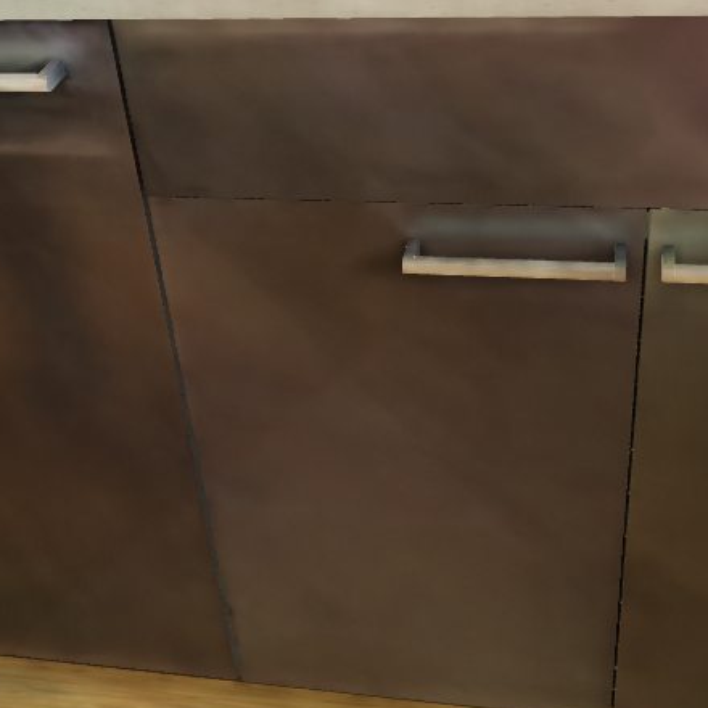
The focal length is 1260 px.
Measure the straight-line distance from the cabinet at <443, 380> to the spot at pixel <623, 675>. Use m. 0.40
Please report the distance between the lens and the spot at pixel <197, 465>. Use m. 1.21
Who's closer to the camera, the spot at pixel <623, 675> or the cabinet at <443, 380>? cabinet at <443, 380>
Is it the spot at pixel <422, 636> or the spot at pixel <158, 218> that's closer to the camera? spot at pixel <158, 218>
